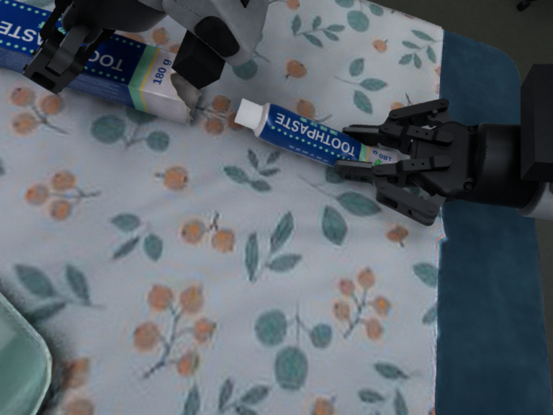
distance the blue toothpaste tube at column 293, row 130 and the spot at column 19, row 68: 0.263 m.
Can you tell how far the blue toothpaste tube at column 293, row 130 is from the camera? 0.338 m.
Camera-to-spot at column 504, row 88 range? 0.480 m.
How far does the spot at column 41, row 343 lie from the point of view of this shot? 0.250 m.
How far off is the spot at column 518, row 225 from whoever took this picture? 0.410 m.
